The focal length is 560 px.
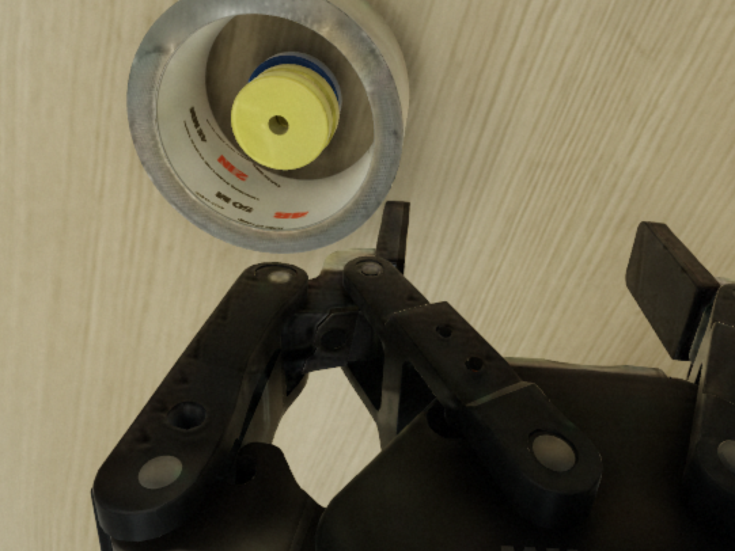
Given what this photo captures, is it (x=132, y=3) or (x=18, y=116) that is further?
(x=18, y=116)

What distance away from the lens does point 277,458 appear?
8.8cm

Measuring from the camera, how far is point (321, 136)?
0.672 ft

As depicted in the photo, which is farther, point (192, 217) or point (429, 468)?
point (192, 217)

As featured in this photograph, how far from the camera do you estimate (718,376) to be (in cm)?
8.8

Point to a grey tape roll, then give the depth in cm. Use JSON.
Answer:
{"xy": [234, 209], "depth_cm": 21.4}

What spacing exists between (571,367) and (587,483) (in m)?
0.032

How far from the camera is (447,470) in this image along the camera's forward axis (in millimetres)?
80

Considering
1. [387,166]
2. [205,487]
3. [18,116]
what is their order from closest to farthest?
[205,487]
[387,166]
[18,116]

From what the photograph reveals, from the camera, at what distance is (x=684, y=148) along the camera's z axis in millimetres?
222

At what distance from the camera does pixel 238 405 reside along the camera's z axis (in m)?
0.088

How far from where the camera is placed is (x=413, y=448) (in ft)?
0.272

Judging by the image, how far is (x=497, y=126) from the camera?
0.226 meters

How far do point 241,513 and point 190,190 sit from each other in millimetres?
146

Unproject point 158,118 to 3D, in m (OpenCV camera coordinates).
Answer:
(-0.070, -0.054, 0.191)

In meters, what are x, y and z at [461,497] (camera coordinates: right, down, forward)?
(0.013, 0.028, 0.076)

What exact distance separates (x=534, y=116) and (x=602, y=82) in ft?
0.098

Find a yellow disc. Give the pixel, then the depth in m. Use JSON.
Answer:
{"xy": [314, 133], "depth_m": 0.205}

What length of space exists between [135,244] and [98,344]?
0.223 feet
